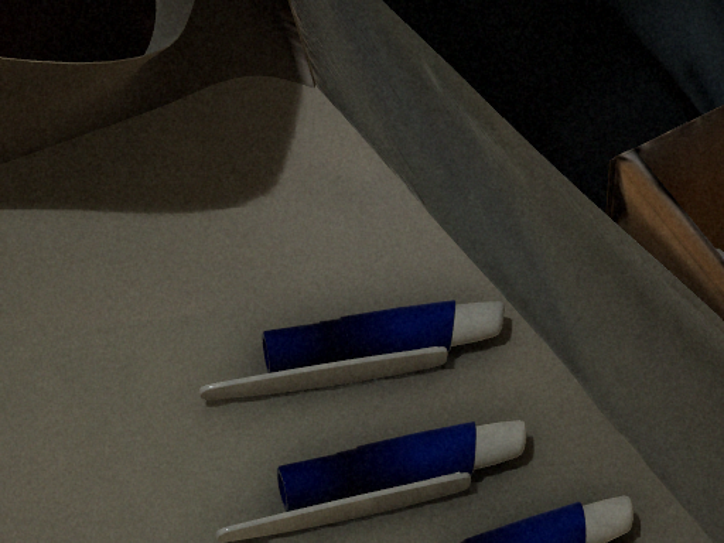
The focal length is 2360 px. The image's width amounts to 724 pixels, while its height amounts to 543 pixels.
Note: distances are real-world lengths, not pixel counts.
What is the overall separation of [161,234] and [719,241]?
0.378ft

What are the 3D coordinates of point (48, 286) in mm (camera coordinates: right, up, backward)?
(-64, -3, -484)

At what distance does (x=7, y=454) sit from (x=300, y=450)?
5.7cm

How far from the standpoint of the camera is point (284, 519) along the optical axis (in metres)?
0.442

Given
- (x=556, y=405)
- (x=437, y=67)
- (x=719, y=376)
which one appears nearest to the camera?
(x=719, y=376)

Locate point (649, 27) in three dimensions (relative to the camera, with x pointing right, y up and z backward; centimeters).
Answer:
(12.4, 10.5, -101.9)

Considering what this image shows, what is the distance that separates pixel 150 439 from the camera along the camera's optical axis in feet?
1.514

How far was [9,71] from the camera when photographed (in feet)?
1.458

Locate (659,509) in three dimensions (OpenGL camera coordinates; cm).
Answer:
(5.7, -4.6, -45.4)

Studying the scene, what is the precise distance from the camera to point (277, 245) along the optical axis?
1.616 ft

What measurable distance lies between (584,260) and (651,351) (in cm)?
2.0

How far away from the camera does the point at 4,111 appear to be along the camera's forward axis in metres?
0.470

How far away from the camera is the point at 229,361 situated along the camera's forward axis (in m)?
0.474

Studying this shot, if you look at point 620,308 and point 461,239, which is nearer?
point 620,308

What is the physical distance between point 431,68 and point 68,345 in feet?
0.318

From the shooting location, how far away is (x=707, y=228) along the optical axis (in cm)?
46.4

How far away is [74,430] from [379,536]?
0.210ft

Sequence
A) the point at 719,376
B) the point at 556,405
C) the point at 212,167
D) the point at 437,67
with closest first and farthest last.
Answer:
the point at 719,376 < the point at 437,67 < the point at 556,405 < the point at 212,167

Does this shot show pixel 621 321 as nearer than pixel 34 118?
Yes

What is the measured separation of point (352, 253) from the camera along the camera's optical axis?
19.35 inches

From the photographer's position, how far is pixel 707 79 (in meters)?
0.990

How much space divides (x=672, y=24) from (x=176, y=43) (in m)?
0.525

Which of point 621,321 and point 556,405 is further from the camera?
point 556,405
